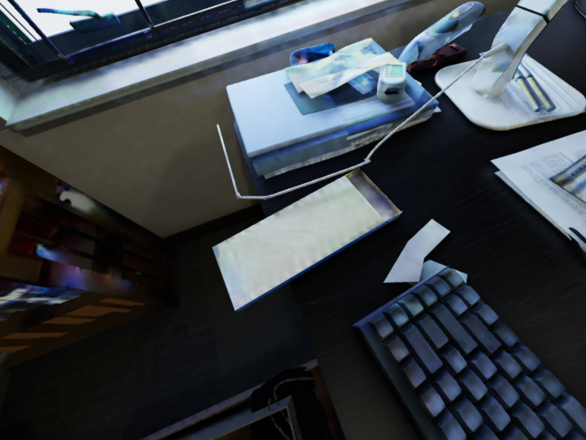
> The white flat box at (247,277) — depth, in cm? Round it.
27
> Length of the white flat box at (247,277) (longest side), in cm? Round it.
25
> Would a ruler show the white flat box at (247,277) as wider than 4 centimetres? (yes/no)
Yes
